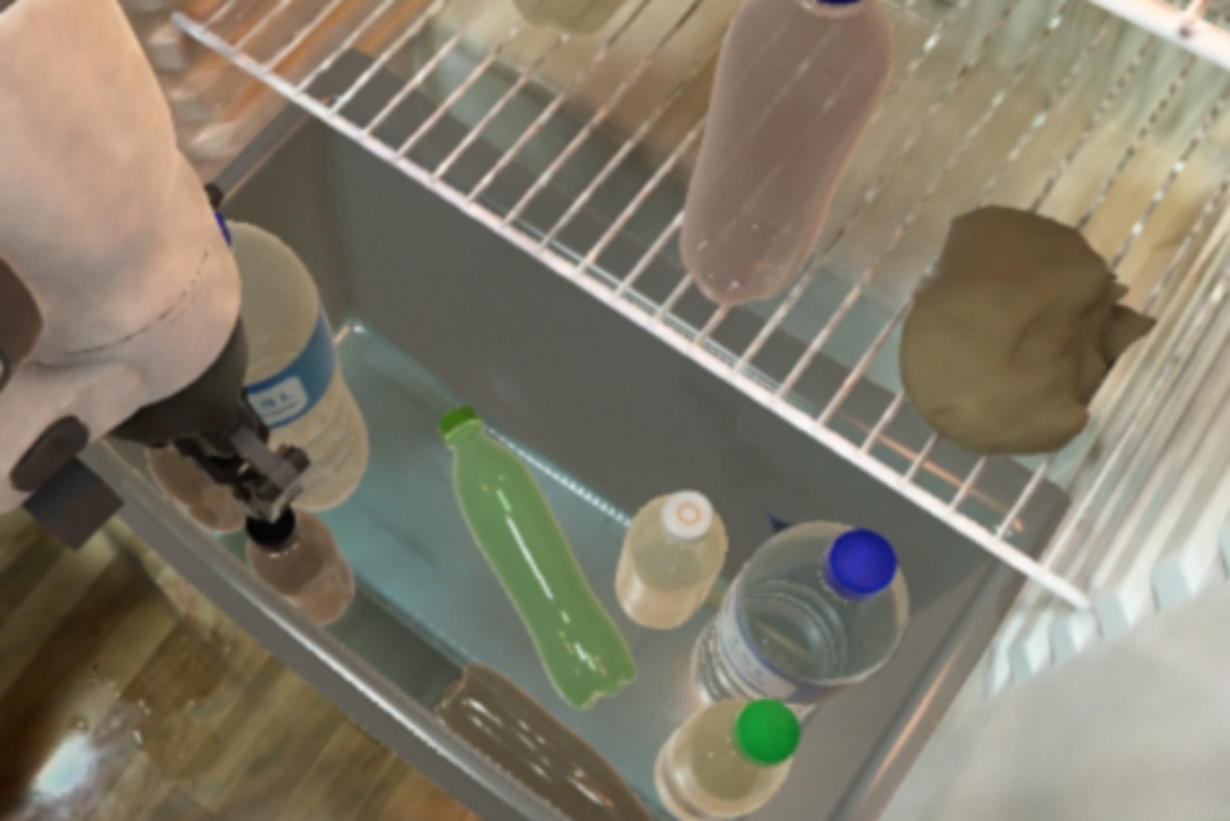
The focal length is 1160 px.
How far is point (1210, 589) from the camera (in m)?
0.383
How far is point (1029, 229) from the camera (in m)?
0.501
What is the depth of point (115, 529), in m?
0.971
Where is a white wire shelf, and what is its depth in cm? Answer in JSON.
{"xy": [1070, 596], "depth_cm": 47.4}
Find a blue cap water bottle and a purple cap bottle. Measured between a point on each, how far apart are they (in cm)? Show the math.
Blue cap water bottle: at (767, 625), depth ≈ 57.0 cm
Purple cap bottle: at (785, 112), depth ≈ 39.2 cm
Difference in the image plane ≈ 20.3 cm
Depth difference = 57.0 - 39.2 = 17.8 cm
Total distance = √(difference in the image plane² + depth difference²) = √(20.3² + 17.8²) = 27.0 cm
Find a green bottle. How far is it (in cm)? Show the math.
Position in the image: (586, 661)
Edges: (460, 425), (607, 696)
Size in the image = √((607 - 460)² + (696 - 425)²) = 308 px
Real size ≈ 21.9 cm
Distance = focal length · real size / size in the image = 1160 · 21.9 / 308 = 82.5 cm
